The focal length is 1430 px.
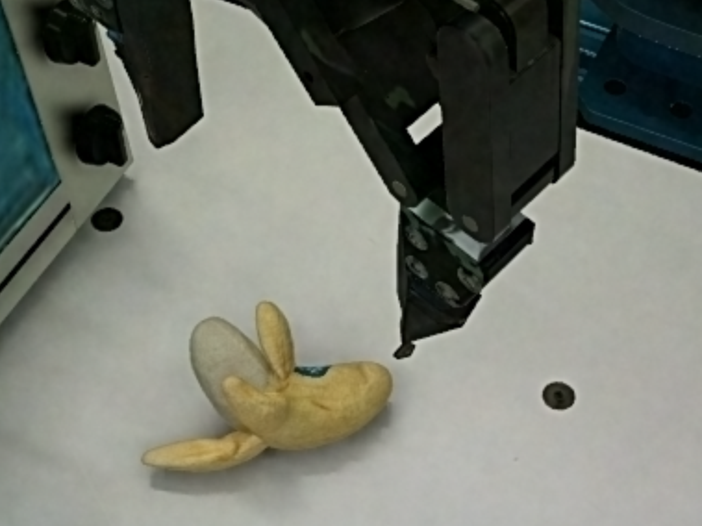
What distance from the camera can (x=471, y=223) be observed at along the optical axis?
295 millimetres

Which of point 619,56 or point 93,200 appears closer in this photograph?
point 93,200

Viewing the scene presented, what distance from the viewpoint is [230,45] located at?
1009 millimetres

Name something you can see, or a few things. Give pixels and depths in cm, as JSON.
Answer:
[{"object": "plush banana", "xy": [262, 376], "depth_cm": 77.5}]

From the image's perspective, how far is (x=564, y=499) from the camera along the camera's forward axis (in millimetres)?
786

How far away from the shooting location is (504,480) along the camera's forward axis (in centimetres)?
79.4

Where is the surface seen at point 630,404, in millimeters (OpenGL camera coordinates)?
(162, -82, -823)

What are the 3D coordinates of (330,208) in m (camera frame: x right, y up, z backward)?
(-0.013, 0.035, -0.917)

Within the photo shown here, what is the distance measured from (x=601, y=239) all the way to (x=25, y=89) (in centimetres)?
35.8

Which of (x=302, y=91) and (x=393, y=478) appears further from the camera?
(x=302, y=91)

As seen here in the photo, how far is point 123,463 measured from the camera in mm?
804

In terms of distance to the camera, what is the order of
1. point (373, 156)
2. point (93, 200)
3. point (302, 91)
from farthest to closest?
point (302, 91)
point (93, 200)
point (373, 156)

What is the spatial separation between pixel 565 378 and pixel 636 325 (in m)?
0.060

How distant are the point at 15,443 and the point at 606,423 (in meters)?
0.332

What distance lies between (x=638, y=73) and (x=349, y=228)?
0.236 meters

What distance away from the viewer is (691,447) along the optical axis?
2.641ft

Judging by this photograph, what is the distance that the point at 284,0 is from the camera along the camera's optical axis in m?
0.281

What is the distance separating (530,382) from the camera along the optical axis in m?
0.834
